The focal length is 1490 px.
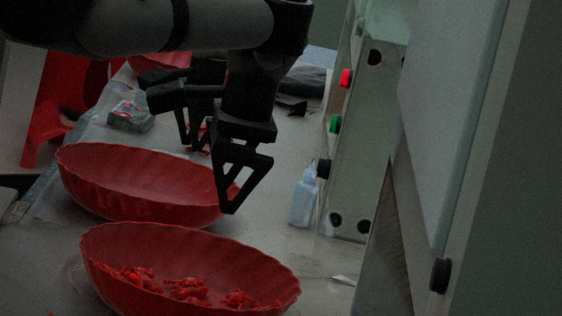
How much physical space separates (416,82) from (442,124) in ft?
0.873

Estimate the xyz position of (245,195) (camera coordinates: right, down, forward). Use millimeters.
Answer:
(-38, 40, 1590)

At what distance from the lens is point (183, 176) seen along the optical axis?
80.53 inches

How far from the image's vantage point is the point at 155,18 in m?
1.342

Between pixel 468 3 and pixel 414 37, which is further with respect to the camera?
pixel 414 37

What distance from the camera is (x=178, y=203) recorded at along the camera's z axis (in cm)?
200.3

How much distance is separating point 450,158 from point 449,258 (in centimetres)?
8.5

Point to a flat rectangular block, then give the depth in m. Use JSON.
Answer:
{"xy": [126, 112], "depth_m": 2.345}

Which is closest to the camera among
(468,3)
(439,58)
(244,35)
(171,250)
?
(468,3)

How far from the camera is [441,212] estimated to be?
1.052 metres

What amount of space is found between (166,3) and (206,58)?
2.845 ft

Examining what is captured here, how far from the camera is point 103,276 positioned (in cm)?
153.9

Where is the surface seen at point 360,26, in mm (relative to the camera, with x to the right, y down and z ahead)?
(107, -177, 1991)

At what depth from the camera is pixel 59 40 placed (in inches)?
52.14

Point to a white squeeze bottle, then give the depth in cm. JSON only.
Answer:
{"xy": [301, 201], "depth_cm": 201.9}

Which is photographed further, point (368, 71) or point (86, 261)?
point (368, 71)

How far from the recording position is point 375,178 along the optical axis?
6.596 feet

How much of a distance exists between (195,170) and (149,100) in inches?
18.41

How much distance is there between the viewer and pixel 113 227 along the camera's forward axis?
1689 mm
